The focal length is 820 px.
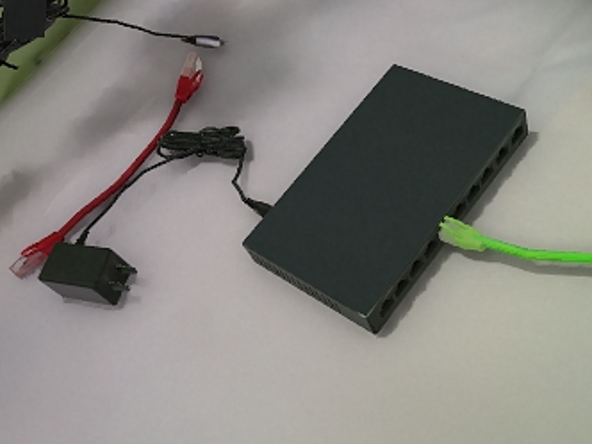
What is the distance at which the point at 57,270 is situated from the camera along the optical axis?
53.2 centimetres

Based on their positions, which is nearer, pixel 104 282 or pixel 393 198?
pixel 393 198

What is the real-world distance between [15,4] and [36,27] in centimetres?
2.4

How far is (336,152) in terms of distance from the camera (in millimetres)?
509

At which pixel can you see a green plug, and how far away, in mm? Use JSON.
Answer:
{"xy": [457, 236], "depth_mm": 448}

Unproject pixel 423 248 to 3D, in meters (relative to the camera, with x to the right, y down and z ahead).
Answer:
(0.071, 0.015, 0.451)

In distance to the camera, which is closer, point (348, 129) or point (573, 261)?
point (573, 261)

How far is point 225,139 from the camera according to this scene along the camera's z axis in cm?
55.6

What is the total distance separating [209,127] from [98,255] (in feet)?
0.407

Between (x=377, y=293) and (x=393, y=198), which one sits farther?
(x=393, y=198)

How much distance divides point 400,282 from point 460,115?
11.1 centimetres

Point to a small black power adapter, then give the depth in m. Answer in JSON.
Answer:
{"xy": [91, 282], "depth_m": 0.515}

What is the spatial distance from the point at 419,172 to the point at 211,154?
0.530ft

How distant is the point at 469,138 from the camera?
0.477 meters

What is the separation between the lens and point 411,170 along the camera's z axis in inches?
18.89

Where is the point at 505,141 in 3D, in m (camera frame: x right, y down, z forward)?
(0.122, -0.047, 0.472)

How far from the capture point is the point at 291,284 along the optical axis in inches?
19.37

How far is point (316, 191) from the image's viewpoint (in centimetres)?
49.7

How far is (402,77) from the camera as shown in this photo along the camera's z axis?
52.4 cm

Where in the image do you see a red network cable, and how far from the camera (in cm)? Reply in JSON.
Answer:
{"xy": [104, 197], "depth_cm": 58.6}
